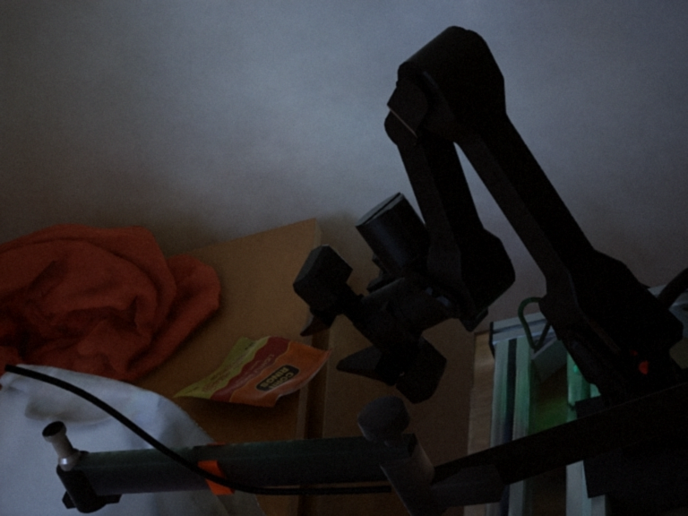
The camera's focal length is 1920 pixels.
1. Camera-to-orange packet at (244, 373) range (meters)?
2.03 metres
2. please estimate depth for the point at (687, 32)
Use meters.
2.20 metres
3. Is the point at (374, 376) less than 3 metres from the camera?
yep
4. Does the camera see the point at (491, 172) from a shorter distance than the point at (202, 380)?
yep
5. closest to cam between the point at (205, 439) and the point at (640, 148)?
the point at (205, 439)
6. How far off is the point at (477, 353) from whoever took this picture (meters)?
2.02 metres
